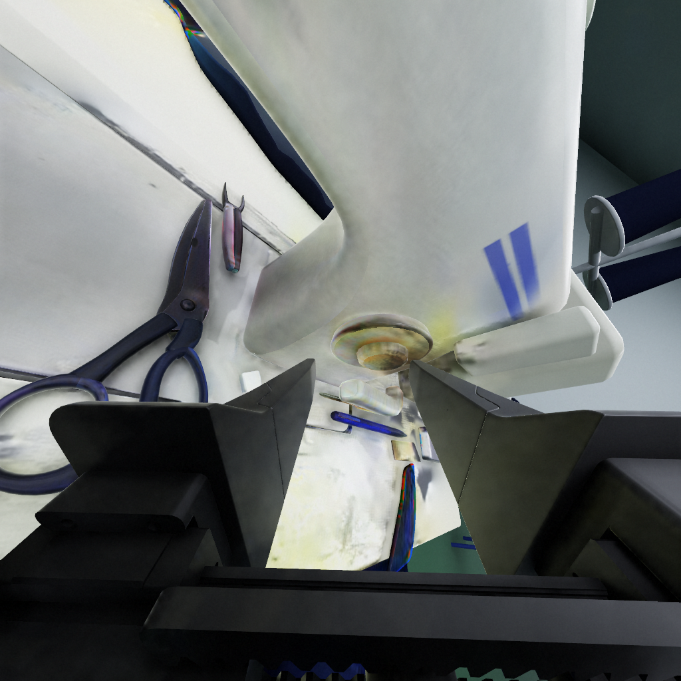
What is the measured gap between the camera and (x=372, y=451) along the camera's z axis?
265mm

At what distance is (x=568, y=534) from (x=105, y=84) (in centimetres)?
35.5

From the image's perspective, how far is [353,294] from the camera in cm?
12.2

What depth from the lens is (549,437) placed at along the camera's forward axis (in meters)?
0.042

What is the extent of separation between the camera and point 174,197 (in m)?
0.182

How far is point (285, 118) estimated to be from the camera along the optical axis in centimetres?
6.3

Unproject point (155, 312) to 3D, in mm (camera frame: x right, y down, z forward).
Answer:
(-126, -19, 147)

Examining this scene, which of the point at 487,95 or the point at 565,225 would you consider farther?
the point at 565,225

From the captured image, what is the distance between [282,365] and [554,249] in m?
0.196

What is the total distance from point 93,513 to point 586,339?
0.643 feet

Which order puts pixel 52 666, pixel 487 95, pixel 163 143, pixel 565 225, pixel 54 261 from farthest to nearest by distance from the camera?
pixel 163 143 > pixel 54 261 > pixel 565 225 > pixel 487 95 > pixel 52 666

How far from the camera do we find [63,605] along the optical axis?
0.105 feet

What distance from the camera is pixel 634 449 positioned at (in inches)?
1.42

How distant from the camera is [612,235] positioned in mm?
266

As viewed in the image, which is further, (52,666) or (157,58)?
(157,58)

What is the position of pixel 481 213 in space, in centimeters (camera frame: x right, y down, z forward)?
(5.6, -5.1, 8.6)

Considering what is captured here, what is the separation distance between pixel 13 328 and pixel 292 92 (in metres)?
0.162
